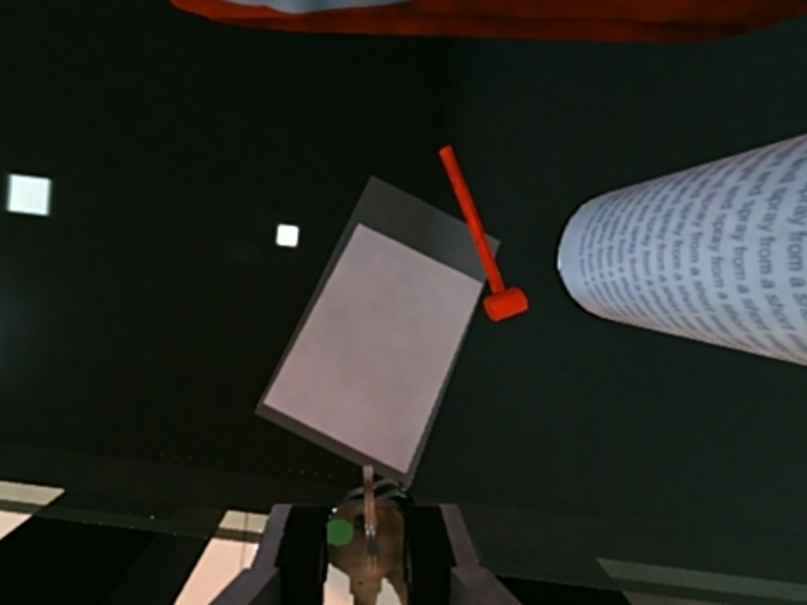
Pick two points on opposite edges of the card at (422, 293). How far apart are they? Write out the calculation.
True span ≈ 11.2 cm
Edges: (341, 457), (470, 198)
Span in the image = √((470 - 341)² + (457 - 198)²) = 289 px
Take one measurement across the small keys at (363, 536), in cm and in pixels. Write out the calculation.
True span ≈ 2.0 cm
Edges: (327, 534), (405, 540)
Span in the image = √((405 - 327)² + (540 - 534)²) = 78 px
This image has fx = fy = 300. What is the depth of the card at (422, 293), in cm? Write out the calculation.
Distance from the camera = focal length × true span / span in the image = 300 × 11.2 / 289 = 11.6 cm
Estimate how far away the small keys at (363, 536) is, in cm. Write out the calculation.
Distance from the camera = focal length × true span / span in the image = 300 × 2.0 / 78 = 7.7 cm
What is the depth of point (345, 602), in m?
0.713
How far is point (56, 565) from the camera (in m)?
0.282
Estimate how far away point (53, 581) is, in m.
0.269
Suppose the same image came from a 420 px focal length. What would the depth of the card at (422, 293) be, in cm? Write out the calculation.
Distance from the camera = focal length × true span / span in the image = 420 × 11.2 / 289 = 16.3 cm
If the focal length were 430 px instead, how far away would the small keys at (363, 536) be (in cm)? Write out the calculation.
Distance from the camera = focal length × true span / span in the image = 430 × 2.0 / 78 = 11.0 cm
